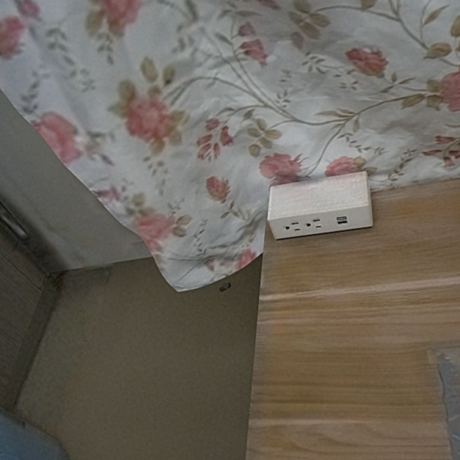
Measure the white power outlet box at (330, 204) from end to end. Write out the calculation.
Actual size ~ 14.1 cm
Opposite edges: (267, 213), (370, 199)
Size in pixels = sqrt((370 - 267)**2 + (213 - 199)**2) = 104 px
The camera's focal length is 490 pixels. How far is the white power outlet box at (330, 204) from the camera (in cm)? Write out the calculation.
Depth = focal length * actual size / size in pixels = 490 * 14.1 / 104 = 66.4 cm
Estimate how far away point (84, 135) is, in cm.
59.4
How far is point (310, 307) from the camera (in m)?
0.637
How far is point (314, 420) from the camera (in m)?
0.544
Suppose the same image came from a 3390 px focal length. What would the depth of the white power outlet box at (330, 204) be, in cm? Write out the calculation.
Depth = focal length * actual size / size in pixels = 3390 * 14.1 / 104 = 459.6 cm
